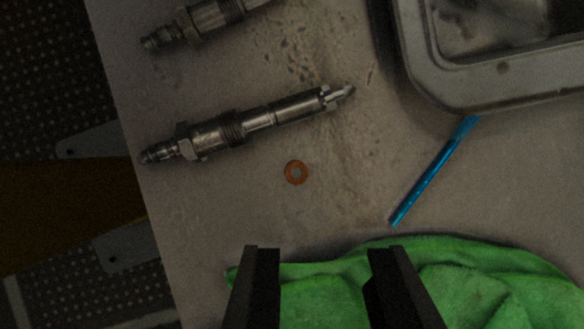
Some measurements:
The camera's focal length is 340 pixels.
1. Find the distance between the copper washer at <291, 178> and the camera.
Roughly 21.4 centimeters from the viewpoint.
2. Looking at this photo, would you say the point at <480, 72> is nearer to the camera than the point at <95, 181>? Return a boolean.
True
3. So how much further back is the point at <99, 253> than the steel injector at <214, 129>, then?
My estimate is 85.9 centimeters.
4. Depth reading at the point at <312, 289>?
Around 20.8 centimeters.
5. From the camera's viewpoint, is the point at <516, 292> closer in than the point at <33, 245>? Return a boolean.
True
